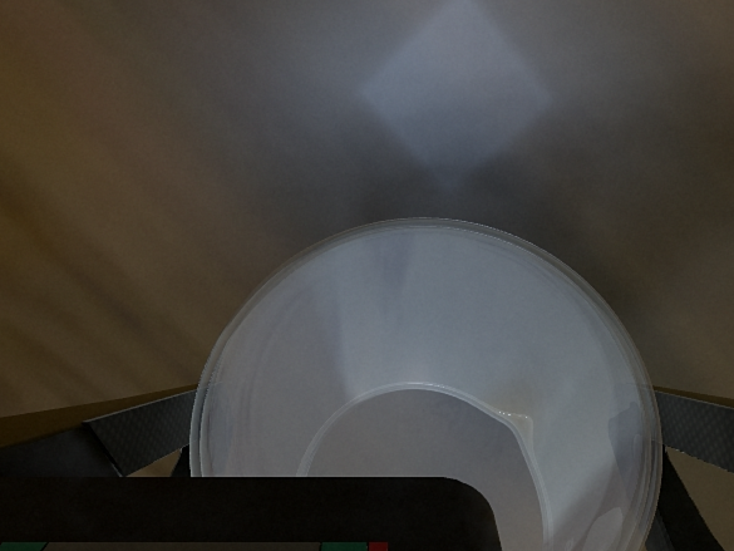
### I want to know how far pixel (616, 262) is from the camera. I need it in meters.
About 0.209 meters

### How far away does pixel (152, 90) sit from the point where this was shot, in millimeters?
About 216 millimeters

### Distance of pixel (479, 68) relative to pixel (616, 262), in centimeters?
About 8.1 centimeters

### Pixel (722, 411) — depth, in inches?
About 3.6 inches

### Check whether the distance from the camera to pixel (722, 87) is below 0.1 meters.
Nope

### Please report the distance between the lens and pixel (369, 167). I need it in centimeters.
About 21.2 centimeters

